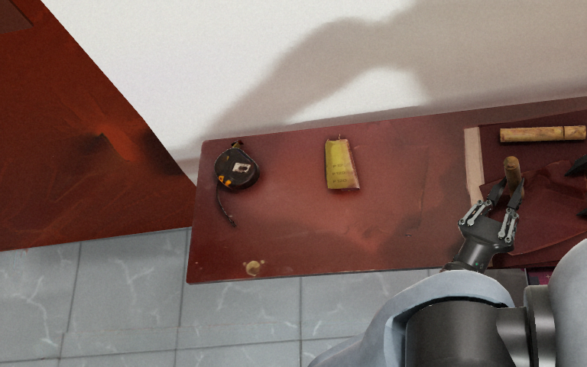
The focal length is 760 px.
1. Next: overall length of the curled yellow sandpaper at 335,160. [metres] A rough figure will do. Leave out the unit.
0.1
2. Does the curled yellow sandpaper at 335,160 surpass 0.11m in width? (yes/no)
no
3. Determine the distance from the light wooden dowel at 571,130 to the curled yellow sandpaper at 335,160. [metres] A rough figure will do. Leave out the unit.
0.4
